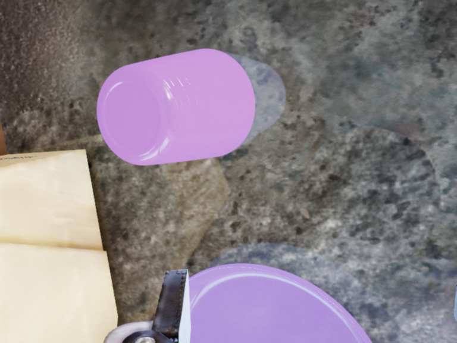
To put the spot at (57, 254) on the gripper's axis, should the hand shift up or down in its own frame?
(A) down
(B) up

A

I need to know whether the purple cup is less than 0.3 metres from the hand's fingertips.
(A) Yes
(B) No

A

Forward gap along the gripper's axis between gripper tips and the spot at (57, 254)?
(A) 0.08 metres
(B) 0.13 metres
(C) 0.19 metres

C

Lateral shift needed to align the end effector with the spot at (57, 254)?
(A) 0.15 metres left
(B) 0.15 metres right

A

